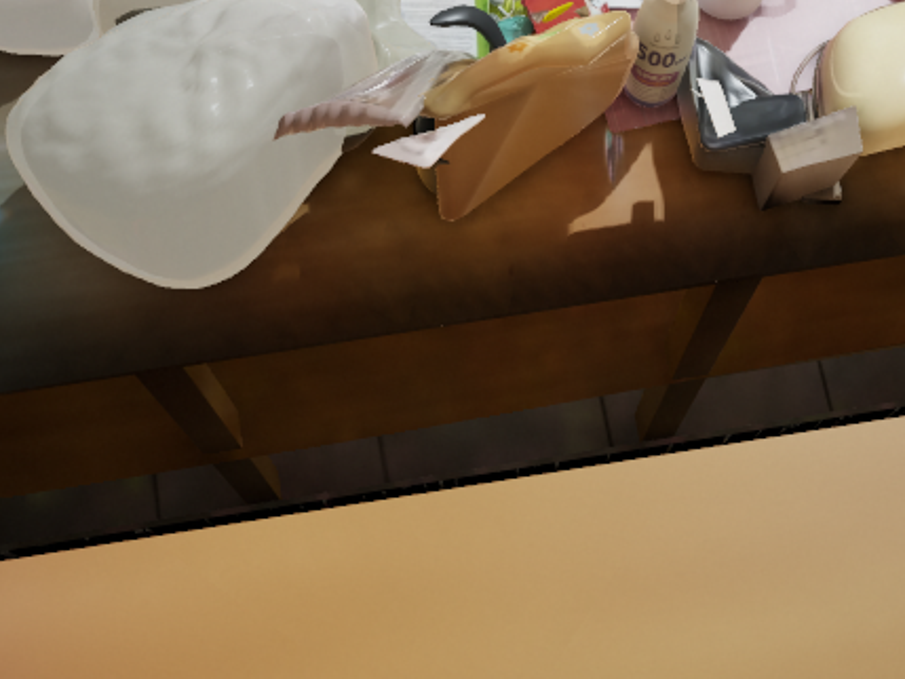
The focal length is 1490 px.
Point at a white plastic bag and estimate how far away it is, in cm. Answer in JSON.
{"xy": [112, 138], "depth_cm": 127.6}
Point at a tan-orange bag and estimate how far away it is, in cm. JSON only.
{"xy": [543, 112], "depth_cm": 143.2}
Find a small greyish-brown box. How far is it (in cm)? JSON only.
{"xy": [809, 154], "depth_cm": 143.6}
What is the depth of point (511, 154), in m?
1.458
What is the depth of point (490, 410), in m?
1.889
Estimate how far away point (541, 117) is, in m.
1.436
